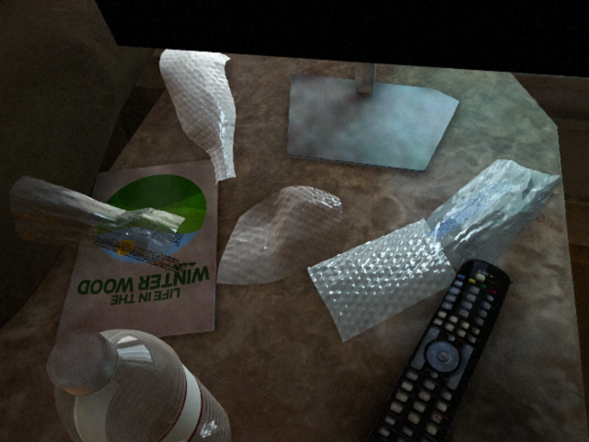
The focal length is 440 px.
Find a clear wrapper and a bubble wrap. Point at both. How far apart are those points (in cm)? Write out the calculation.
Clear wrapper: pixel (60, 210), depth ≈ 42.3 cm
Bubble wrap: pixel (315, 228), depth ≈ 43.1 cm
Difference in the image plane ≈ 24.5 cm
Depth difference = 43.1 - 42.3 = 0.8 cm
Distance = √(difference in the image plane² + depth difference²) = √(24.5² + 0.8²) = 24.5 cm
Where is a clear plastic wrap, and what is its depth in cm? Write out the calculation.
Location: (413, 265)
Edges: (325, 304), (433, 251)
Apparent span = √((433 - 325)² + (304 - 251)²) = 120 px
Real span ≈ 11.5 cm
Depth = focal length × real span / apparent span = 440 × 11.5 / 120 = 42.2 cm
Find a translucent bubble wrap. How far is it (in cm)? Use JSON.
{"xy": [205, 100], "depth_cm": 56.4}
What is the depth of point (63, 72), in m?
0.507
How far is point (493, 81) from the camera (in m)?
0.608
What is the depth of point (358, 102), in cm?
60.0
